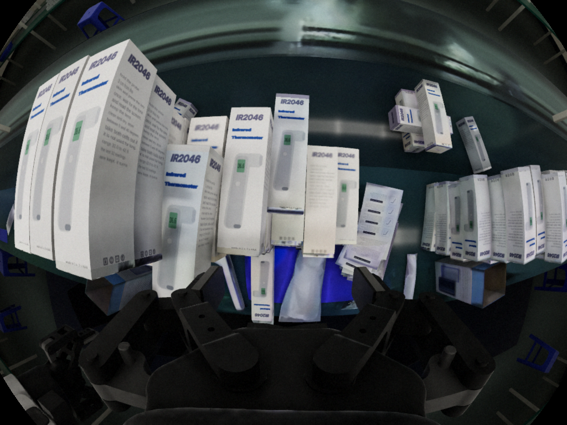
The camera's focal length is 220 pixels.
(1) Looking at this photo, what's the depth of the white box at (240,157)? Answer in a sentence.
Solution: In camera coordinates, the white box at (240,157) has a depth of 23.9 centimeters.
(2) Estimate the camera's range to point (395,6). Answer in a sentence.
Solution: Along the camera's viewing axis, point (395,6) is 53.5 centimeters out.
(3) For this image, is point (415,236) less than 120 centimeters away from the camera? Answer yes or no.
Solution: Yes.
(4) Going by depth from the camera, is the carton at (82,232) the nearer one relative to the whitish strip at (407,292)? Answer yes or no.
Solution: Yes.
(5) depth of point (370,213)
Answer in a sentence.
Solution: Point (370,213) appears at a camera distance of 43.6 centimeters.
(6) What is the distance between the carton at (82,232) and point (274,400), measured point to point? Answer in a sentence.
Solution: Measured in 3D, the distance from the carton at (82,232) to point (274,400) is 13.7 centimeters.
